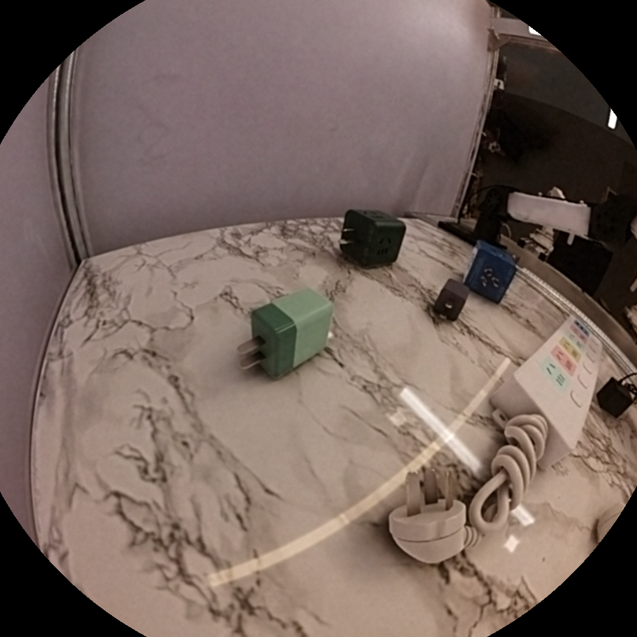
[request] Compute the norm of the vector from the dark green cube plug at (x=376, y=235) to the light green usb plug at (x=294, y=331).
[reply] 17.4 cm
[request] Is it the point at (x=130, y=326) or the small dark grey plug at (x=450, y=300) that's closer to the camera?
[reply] the point at (x=130, y=326)
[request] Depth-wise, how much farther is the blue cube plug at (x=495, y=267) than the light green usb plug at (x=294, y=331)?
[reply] 12.4 cm
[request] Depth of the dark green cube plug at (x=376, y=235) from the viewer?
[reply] 25.5 cm
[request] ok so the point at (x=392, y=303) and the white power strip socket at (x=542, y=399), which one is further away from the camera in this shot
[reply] the point at (x=392, y=303)
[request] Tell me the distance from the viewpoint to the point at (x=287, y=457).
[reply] 11.2 cm
